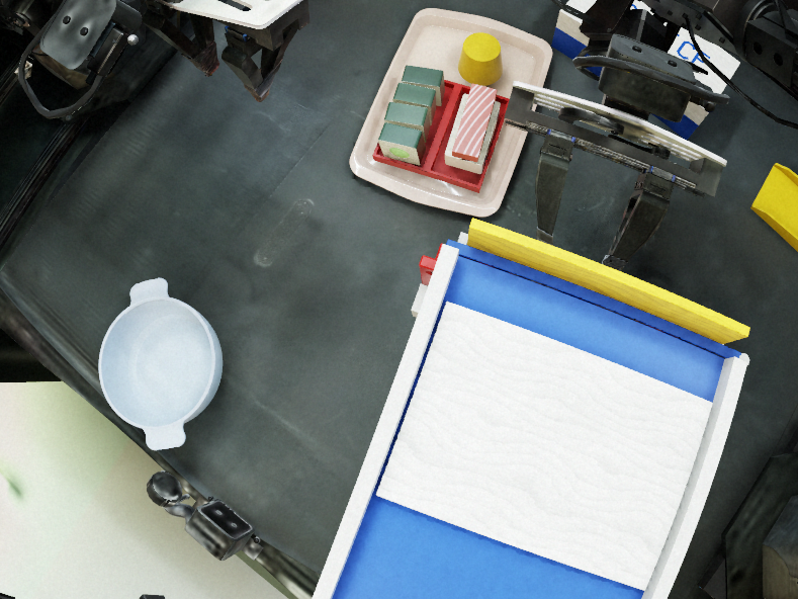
To grasp the white rectangular board at (594, 505), the gripper must open about 0.100m.
